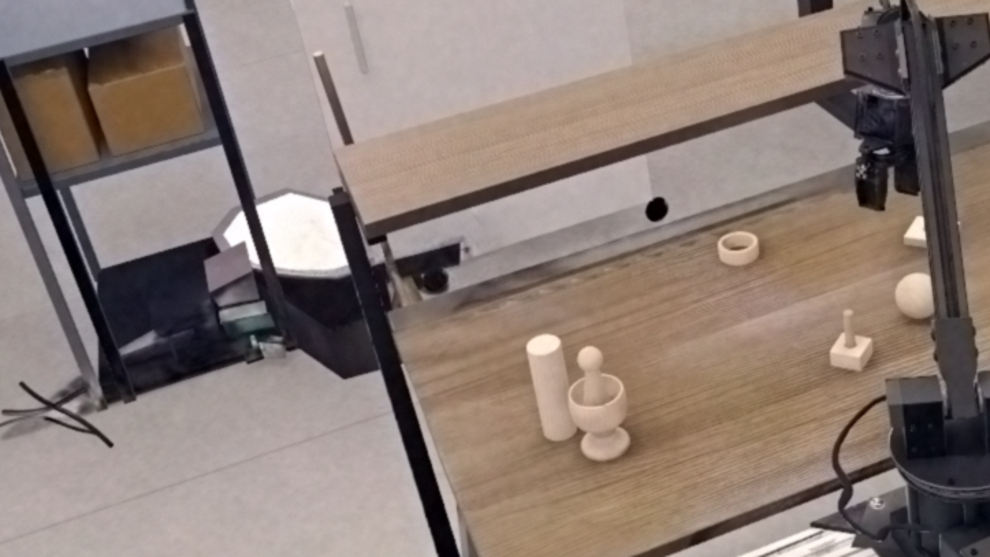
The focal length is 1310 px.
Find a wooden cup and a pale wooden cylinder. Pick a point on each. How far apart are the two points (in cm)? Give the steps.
Wooden cup: at (598, 422), depth: about 106.3 cm
Pale wooden cylinder: at (555, 393), depth: about 109.5 cm
Offset in the image plane: about 4.0 cm
Depth offset = 109.5 - 106.3 = 3.2 cm
Total distance = sqrt(offset in the image plane^2 + depth offset^2) = sqrt(4.0^2 + 3.2^2) = 5.1 cm
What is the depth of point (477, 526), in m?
1.038
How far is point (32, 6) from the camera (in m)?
2.464
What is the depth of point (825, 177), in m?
1.460
